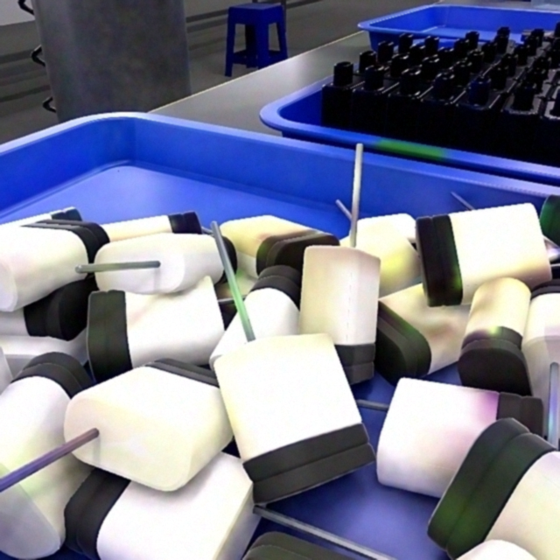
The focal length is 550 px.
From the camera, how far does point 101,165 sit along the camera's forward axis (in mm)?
413

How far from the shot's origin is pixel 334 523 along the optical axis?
169 mm

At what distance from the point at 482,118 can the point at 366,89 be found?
83 millimetres

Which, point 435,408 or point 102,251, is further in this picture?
point 102,251

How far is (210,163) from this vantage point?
389 millimetres

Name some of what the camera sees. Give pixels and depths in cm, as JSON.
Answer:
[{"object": "white cap", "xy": [486, 238], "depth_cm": 22.4}]

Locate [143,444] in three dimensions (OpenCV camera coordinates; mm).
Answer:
(-37, 44, 148)

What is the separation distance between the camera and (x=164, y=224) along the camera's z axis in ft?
0.839

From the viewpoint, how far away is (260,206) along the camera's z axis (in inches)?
14.10

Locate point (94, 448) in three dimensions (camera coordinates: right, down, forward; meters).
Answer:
(-0.052, 0.047, 0.153)

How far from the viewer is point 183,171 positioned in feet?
1.318

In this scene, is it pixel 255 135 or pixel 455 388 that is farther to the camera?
pixel 255 135

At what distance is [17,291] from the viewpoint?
0.185 m

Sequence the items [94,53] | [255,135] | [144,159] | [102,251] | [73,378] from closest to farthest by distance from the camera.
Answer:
[73,378] < [102,251] < [255,135] < [144,159] < [94,53]

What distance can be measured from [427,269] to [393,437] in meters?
0.079

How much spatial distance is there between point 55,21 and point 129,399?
510 mm

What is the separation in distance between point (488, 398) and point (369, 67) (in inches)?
10.92

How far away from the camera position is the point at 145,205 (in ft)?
1.185
